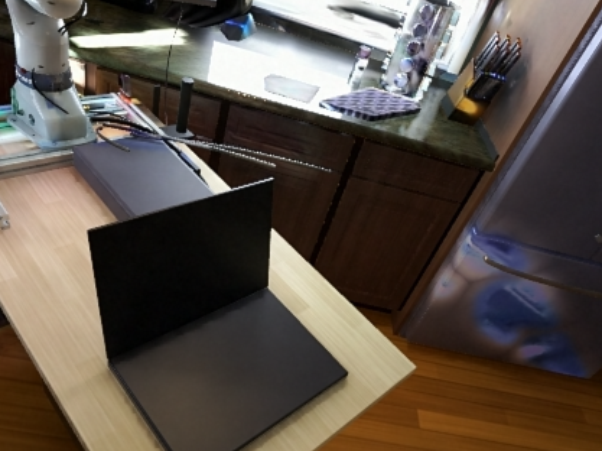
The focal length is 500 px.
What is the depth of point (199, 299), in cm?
95.5
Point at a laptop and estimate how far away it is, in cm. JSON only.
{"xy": [244, 343], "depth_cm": 96.3}
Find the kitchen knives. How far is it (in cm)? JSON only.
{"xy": [482, 88], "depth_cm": 171.9}
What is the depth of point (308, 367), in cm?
96.1
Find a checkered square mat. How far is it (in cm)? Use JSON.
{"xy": [363, 99], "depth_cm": 171.4}
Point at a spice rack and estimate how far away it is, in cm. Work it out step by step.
Location: (416, 64)
Edges: (396, 31), (444, 49)
Span in pixels = sqrt((444 - 396)**2 + (49 - 31)**2) = 51 px
Real span ~ 18.4 cm
Depth = focal length * real span / span in pixels = 500 * 18.4 / 51 = 180.4 cm
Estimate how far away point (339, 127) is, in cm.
160.7
